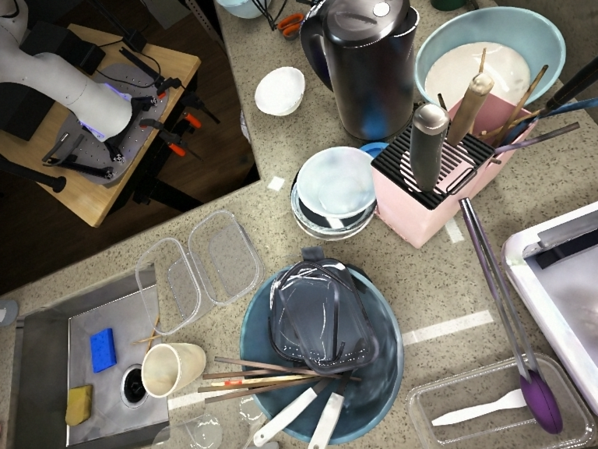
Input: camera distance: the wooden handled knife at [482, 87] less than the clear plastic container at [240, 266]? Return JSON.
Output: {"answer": true}
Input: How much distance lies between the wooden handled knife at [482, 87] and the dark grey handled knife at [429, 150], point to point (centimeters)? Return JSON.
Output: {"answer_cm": 5.7}
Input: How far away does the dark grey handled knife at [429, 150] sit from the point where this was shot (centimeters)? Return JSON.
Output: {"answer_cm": 22.5}
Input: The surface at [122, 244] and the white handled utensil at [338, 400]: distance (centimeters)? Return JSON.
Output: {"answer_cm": 68.0}
